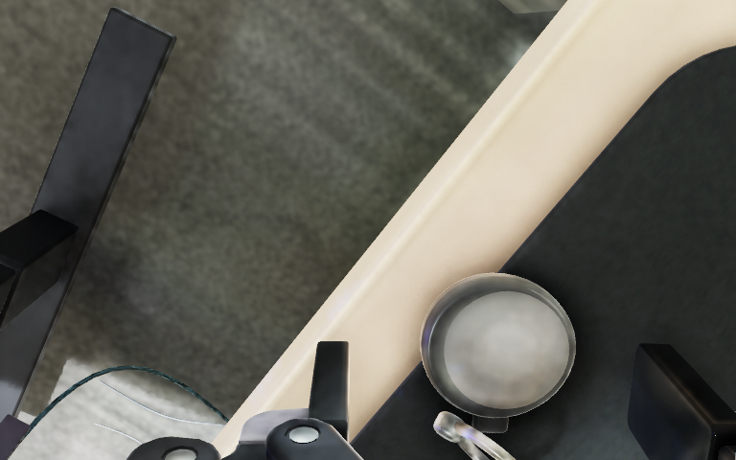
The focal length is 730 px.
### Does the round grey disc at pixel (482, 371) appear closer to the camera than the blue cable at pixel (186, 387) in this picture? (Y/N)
Y

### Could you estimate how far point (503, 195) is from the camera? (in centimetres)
17.8 cm

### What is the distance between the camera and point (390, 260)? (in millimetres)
183 mm

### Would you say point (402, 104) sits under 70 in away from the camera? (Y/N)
Y

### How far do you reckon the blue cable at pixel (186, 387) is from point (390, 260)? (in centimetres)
70.9 cm

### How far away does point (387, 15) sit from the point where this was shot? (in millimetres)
887 mm

